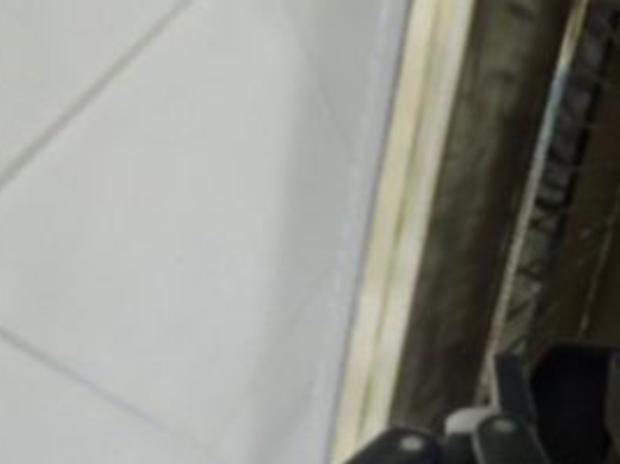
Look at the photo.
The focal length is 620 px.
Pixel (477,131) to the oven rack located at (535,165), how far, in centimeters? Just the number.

4.1

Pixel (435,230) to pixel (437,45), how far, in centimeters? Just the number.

6.2

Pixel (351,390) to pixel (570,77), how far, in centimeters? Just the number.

15.9

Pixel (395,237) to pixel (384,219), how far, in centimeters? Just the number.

1.0

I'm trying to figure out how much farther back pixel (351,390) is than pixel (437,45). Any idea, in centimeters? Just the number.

2.8

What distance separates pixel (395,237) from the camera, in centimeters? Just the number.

19.8

